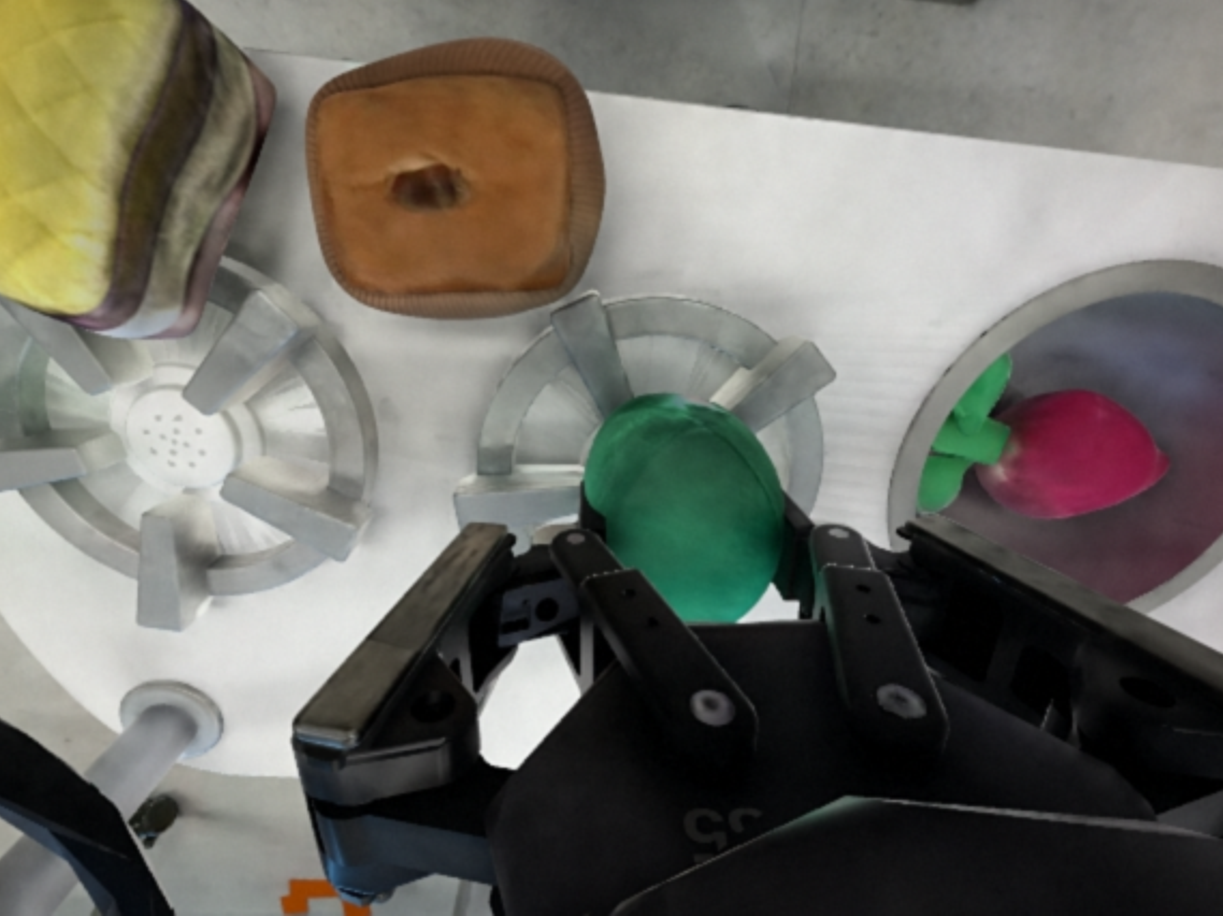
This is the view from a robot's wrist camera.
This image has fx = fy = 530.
Prompt: For a two-finger grasp, how wide is the brown plush toy at [484, 132]? I need it in centimetres. No need to be exact. Number only.
Response: 7

